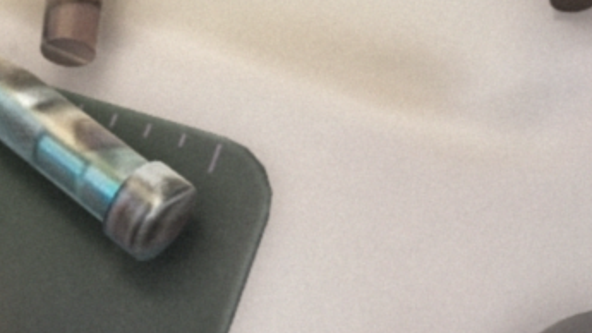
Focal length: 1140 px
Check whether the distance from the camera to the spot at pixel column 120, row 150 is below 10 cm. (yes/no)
no
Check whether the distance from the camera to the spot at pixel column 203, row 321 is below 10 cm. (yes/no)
no
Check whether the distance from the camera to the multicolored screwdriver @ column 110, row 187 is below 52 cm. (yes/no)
yes
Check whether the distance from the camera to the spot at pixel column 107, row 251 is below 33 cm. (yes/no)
yes
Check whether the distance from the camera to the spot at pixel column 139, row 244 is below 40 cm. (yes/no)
yes
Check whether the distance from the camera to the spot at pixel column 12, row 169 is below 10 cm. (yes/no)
no
